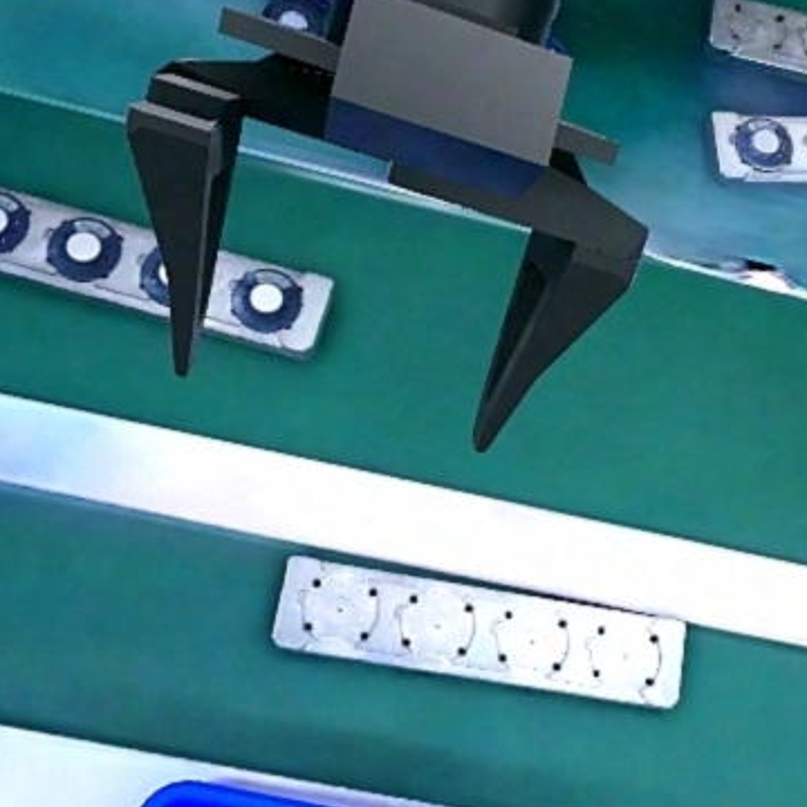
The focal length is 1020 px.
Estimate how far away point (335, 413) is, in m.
0.563
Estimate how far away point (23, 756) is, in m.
0.488
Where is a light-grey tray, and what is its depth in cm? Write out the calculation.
Location: (353, 601)
Edge pixels: (280, 600), (681, 667)
Span in the image = sqrt((681 - 280)^2 + (667 - 600)^2) = 407 px
Real span: about 21.1 cm
Depth = focal length * real span / span in the image = 1020 * 21.1 / 407 = 52.9 cm
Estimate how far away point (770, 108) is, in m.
0.666
